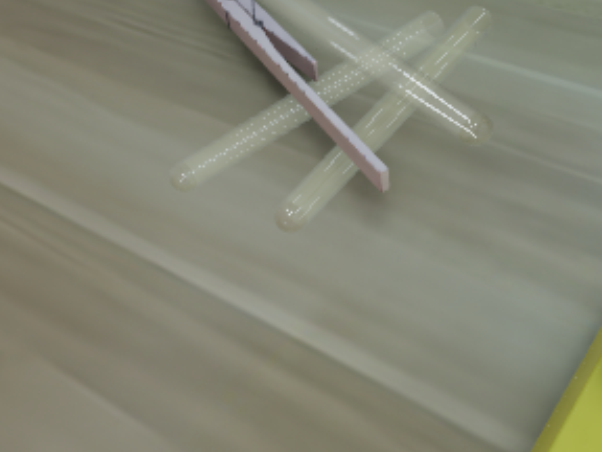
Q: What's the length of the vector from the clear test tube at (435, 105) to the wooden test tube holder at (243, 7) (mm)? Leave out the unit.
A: 119
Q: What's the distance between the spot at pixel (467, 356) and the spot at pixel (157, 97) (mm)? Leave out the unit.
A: 190
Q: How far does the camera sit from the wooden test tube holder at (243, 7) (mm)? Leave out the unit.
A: 384
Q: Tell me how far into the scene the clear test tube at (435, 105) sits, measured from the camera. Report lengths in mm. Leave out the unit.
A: 323
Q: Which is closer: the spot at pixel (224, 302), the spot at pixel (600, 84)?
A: spot at pixel (224, 302)
